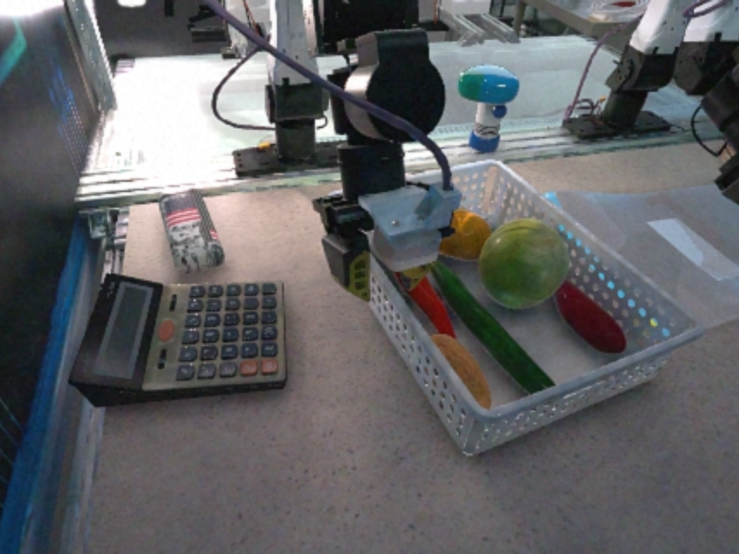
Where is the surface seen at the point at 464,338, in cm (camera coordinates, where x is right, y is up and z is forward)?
(10.3, -6.6, 54.3)

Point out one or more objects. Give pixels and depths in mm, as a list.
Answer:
- green cabbage [511,264]: 531 mm
- dark red vegetable [589,331]: 525 mm
- printed case [194,244]: 600 mm
- green cucumber [464,314]: 541 mm

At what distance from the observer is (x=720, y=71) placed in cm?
69.3

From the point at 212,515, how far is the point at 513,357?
0.30 m

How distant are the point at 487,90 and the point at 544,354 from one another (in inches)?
17.66

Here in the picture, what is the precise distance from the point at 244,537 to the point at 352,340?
21.7cm

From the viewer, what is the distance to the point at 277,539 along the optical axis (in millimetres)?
386

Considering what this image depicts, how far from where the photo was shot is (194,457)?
43.2cm

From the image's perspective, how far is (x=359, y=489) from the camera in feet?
1.37

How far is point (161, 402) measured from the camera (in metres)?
0.47

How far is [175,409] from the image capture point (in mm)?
467

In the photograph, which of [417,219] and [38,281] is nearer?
[417,219]

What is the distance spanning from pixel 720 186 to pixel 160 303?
71.5 centimetres

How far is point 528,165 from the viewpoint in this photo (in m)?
0.84

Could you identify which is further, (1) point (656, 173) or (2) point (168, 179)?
(1) point (656, 173)

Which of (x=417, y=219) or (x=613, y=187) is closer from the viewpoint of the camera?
(x=417, y=219)

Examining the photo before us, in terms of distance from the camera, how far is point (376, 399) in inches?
19.09

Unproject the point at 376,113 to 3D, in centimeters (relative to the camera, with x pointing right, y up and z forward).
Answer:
(0.4, 9.9, 30.4)
